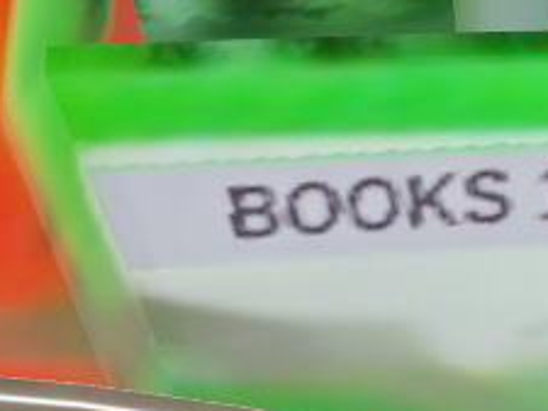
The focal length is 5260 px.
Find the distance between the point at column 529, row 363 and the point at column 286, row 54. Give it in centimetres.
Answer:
7.1 cm
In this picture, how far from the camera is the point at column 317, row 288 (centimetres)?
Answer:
50.2 cm
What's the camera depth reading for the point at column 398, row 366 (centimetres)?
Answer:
51.9 cm
